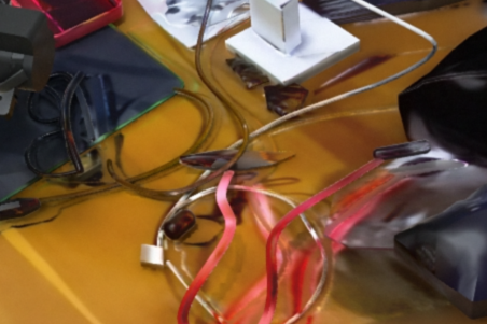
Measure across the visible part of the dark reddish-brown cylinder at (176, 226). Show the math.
True size ~ 3.3 cm
Opposite edges: (166, 235), (193, 213)
Size in pixels = sqrt((193 - 166)**2 + (235 - 213)**2) = 35 px
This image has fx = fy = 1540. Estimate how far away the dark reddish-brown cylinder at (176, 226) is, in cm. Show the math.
Depth = focal length * true size / size in pixels = 1540 * 3.3 / 35 = 145.2 cm
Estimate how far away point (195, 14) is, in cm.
168.7
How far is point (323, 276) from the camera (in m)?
1.42
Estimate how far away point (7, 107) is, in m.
1.44
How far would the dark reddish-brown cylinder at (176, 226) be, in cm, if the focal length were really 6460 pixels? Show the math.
Depth = focal length * true size / size in pixels = 6460 * 3.3 / 35 = 609.1 cm
